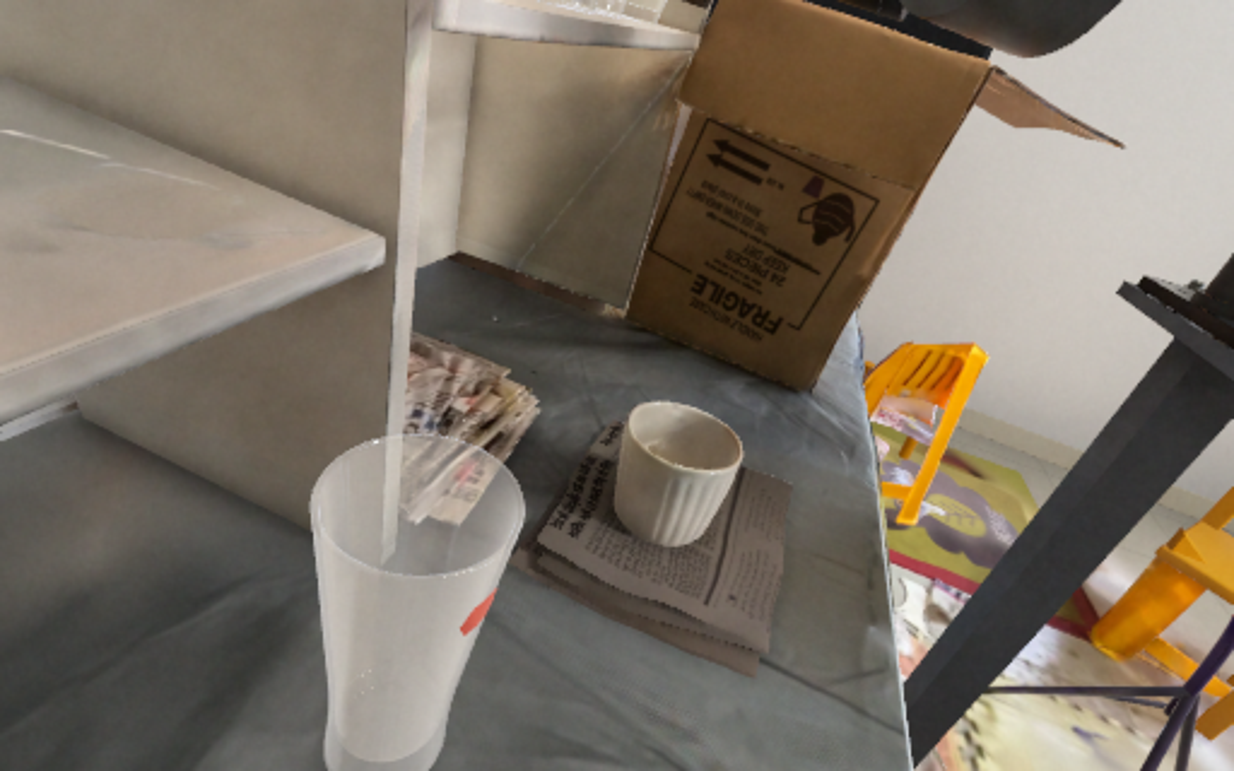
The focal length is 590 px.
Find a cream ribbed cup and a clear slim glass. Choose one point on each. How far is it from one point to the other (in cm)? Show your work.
Cream ribbed cup: pixel (666, 466), depth: about 33.9 cm
Clear slim glass: pixel (420, 622), depth: about 16.7 cm
Offset in the image plane: about 8.7 cm
Depth offset = 33.9 - 16.7 = 17.2 cm
Distance = sqrt(offset in the image plane^2 + depth offset^2) = sqrt(8.7^2 + 17.2^2) = 19.3 cm
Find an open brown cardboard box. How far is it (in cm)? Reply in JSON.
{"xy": [798, 97], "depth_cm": 51.2}
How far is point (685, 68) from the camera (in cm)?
53.3
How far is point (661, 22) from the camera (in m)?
0.524
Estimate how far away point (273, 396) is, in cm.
28.8
